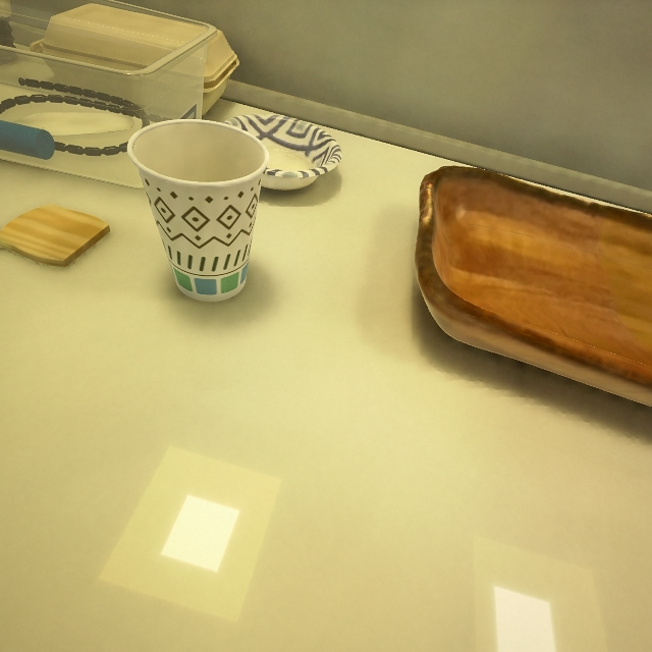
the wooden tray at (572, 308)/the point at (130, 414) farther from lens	the wooden tray at (572, 308)
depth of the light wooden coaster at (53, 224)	34.3 cm
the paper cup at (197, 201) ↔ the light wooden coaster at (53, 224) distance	18.9 cm
